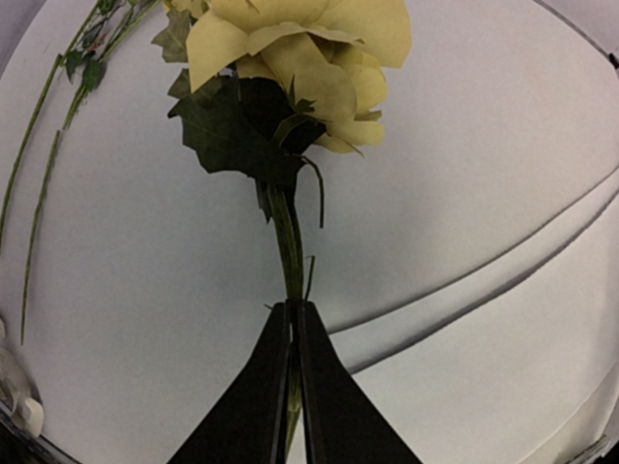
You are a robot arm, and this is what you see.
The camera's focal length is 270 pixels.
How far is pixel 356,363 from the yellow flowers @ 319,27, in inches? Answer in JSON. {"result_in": 7.1}
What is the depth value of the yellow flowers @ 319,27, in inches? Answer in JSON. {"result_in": 2.4}
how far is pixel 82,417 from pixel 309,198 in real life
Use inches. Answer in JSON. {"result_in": 12.0}
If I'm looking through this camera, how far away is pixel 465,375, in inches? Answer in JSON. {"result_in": 6.3}
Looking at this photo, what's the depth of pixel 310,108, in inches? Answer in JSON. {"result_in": 3.1}
